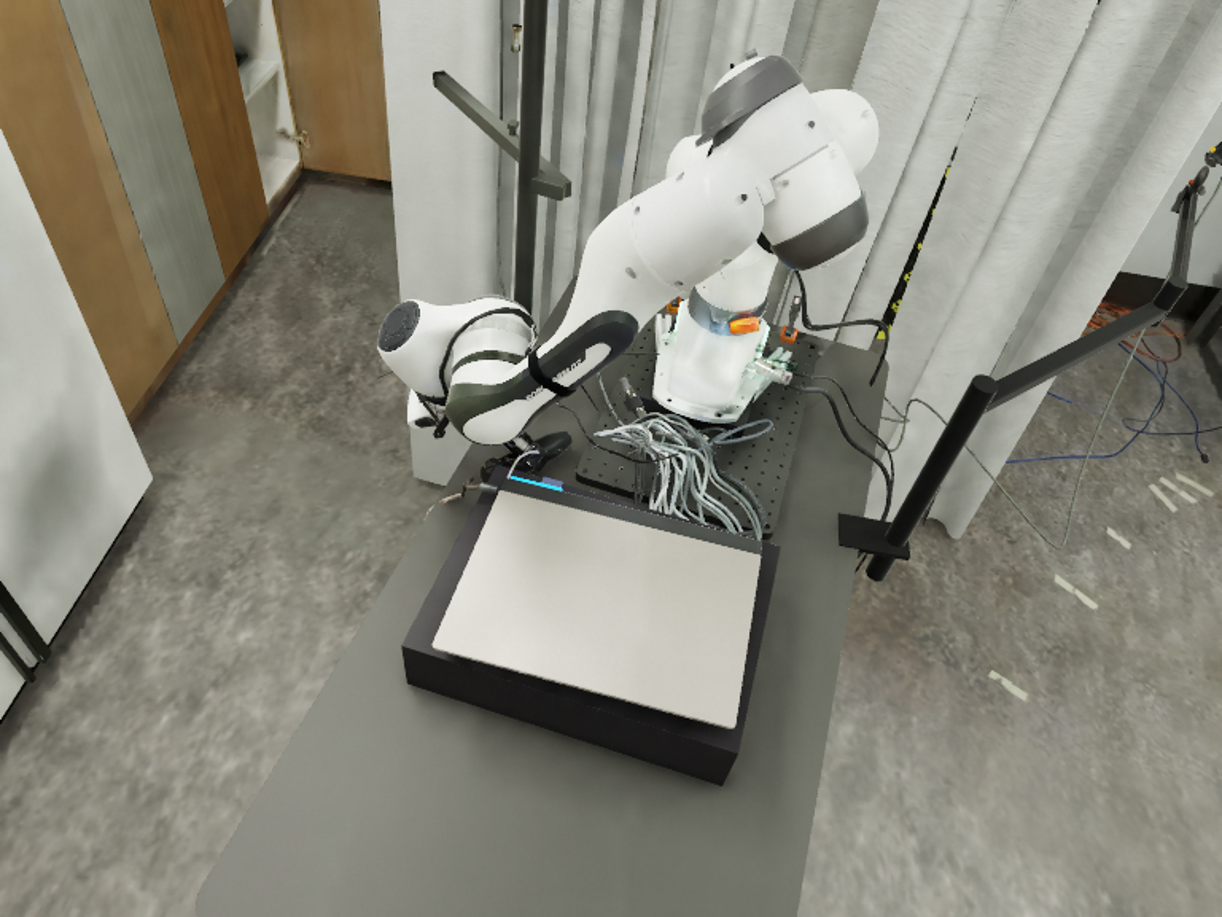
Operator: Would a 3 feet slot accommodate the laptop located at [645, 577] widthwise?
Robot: yes
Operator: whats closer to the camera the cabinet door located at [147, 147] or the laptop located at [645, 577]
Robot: laptop
